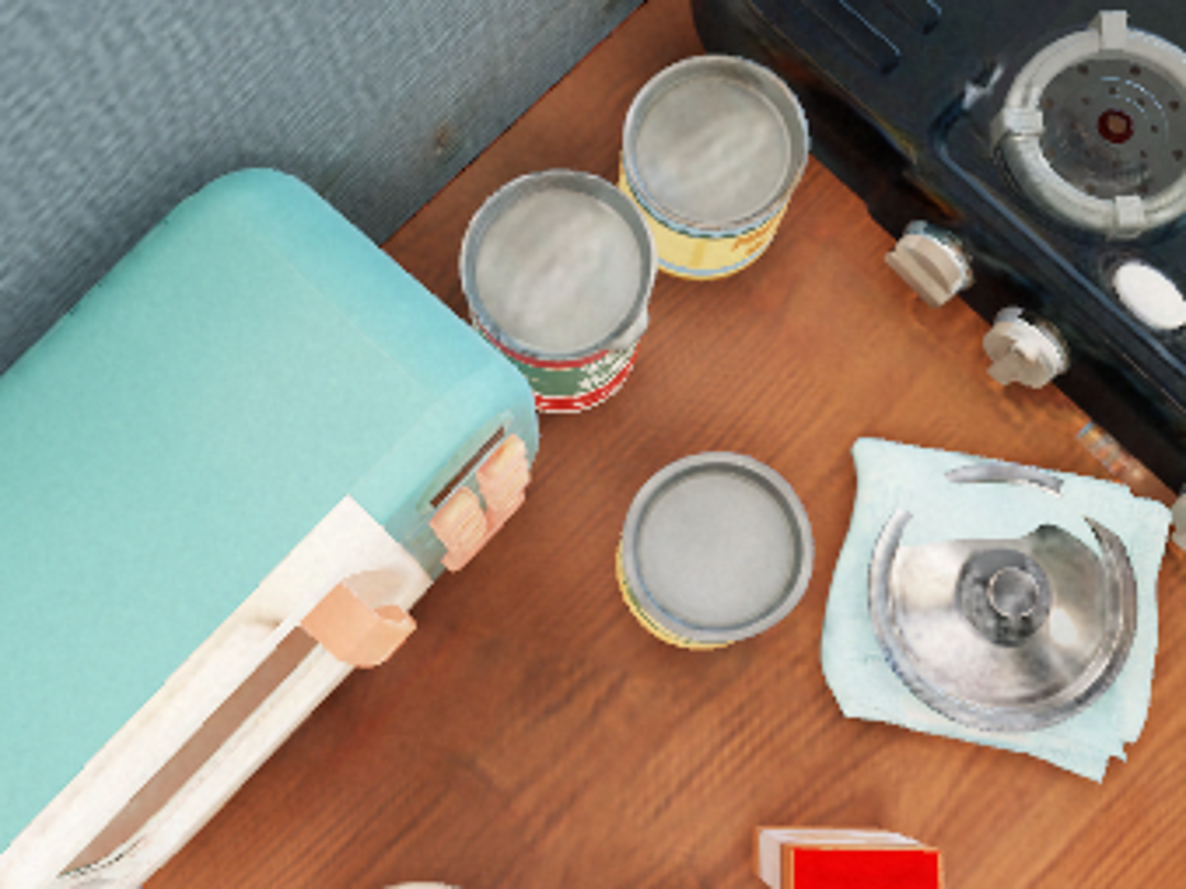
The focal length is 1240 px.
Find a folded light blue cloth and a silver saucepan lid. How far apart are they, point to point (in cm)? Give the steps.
Folded light blue cloth: pixel (855, 656), depth ≈ 46.6 cm
Silver saucepan lid: pixel (1051, 642), depth ≈ 45.7 cm
Difference in the image plane ≈ 7.0 cm
Depth difference = 46.6 − 45.7 = 0.9 cm
Distance = √(difference in the image plane² + depth difference²) = √(7.0² + 0.9²) = 7.1 cm
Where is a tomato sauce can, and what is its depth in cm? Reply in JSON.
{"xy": [551, 306], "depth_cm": 41.8}
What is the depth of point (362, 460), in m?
0.33
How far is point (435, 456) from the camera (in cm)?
33.3
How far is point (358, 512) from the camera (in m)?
0.33
